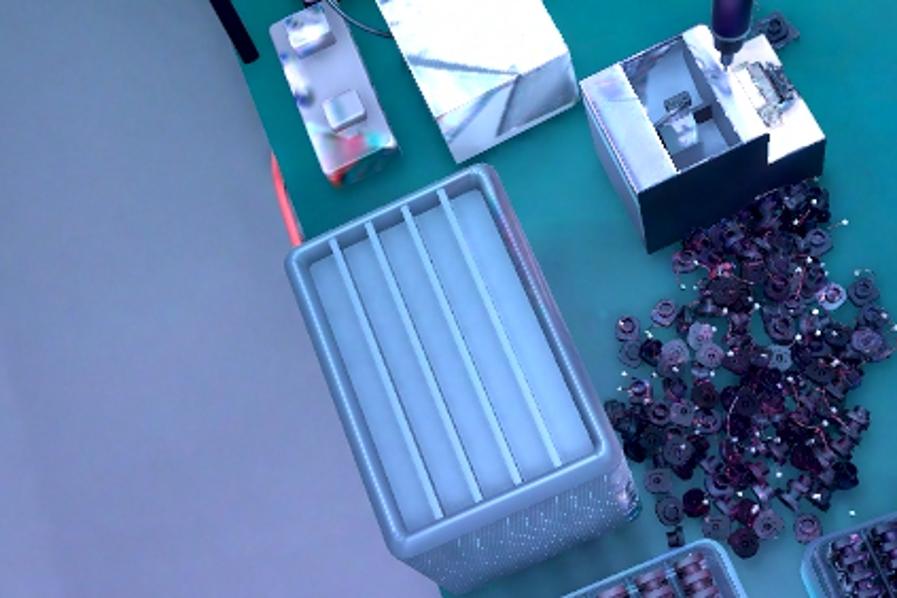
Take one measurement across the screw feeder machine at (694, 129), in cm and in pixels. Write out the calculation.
Actual size ≈ 18.2 cm
Edges: (606, 172), (790, 84)
Size in pixels = √((790 - 606)² + (172 - 84)²) = 204 px
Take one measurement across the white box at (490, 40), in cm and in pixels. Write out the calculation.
Actual size ≈ 14.4 cm
Edges: (413, 80), (548, 12)
Size in pixels = √((548 - 413)² + (80 - 12)²) = 151 px
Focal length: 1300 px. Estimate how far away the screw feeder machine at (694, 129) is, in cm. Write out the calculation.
Depth = focal length × actual size / size in pixels = 1300 × 18.2 / 204 = 116.0 cm
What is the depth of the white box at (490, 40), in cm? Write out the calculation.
Depth = focal length × actual size / size in pixels = 1300 × 14.4 / 151 = 124.0 cm
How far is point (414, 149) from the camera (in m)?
1.35
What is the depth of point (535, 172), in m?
1.31
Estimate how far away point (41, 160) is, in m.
2.37
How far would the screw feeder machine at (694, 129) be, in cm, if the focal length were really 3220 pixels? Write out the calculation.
Depth = focal length × actual size / size in pixels = 3220 × 18.2 / 204 = 287.3 cm
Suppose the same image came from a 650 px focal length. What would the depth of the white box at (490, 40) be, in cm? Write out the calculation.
Depth = focal length × actual size / size in pixels = 650 × 14.4 / 151 = 62.0 cm
